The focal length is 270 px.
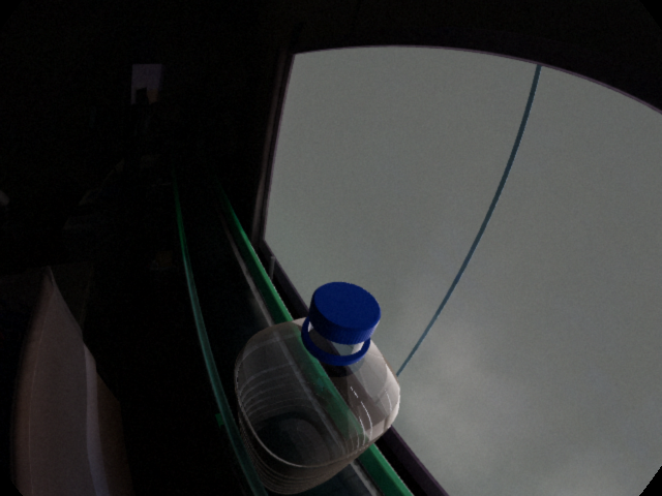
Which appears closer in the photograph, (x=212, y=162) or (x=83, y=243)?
(x=83, y=243)

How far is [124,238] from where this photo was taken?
1196mm

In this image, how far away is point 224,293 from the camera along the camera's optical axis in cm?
60.4

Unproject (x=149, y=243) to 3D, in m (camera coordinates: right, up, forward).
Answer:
(-1.340, 0.034, 1.709)

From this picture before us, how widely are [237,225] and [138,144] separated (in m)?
0.754

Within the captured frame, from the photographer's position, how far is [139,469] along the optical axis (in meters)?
0.547

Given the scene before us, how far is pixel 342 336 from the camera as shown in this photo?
155mm

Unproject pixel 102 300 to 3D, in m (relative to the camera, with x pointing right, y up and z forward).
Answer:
(-1.198, -0.274, 1.065)

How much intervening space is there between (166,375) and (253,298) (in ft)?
3.197

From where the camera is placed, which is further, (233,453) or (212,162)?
(212,162)

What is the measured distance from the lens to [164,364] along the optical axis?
115.7cm

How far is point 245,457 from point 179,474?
3.186 ft

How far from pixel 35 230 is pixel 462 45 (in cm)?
288.6

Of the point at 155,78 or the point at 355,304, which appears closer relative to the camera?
the point at 355,304

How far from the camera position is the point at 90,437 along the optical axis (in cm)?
23.0

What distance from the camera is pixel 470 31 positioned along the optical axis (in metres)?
0.191

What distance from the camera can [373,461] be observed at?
10.76 inches
